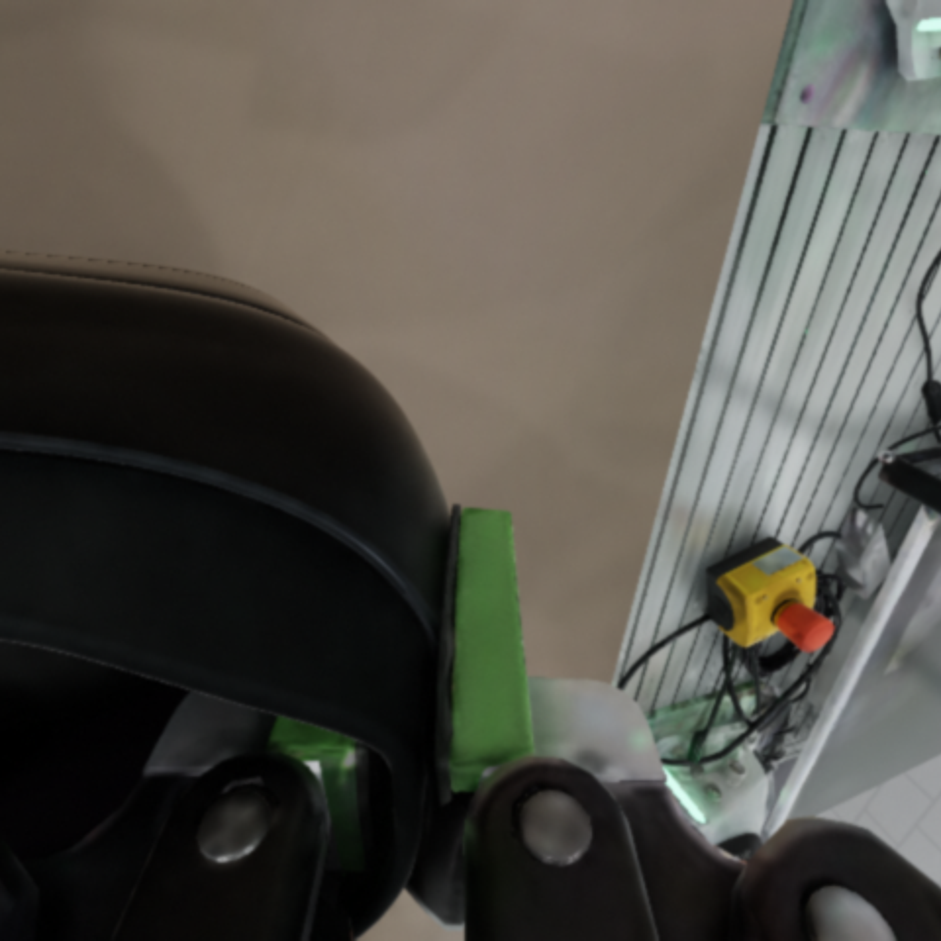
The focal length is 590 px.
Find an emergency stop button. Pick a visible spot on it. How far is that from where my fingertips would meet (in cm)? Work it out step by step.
Where the fingertips would meet: at (427, 569), depth ≈ 8.7 cm
Emergency stop button: at (747, 583), depth ≈ 53.9 cm
Forward = object depth - fingertip depth = 53.9 - 8.7 = 45.2 cm
Right of the fingertips ≈ 26.3 cm
Down from the fingertips ≈ 8.8 cm
Straight-line distance = sqrt(forward^2 + right^2 + down^2) = sqrt(45.2^2 + 26.3^2 + 8.8^2) = 53.0 cm
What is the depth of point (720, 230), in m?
0.227
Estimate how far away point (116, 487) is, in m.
0.053
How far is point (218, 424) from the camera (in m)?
0.061
